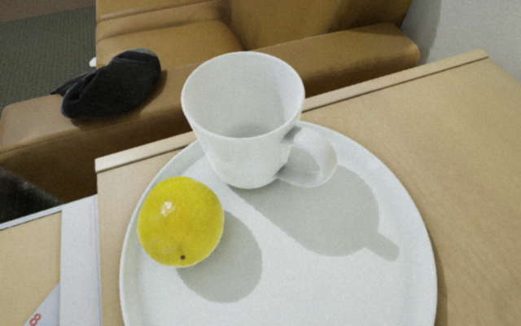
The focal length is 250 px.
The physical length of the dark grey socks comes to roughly 0.152 m.
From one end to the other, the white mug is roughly 0.120 m.
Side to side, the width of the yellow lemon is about 0.065 m.
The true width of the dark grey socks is 0.068 m.
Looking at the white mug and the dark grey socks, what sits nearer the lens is the white mug.
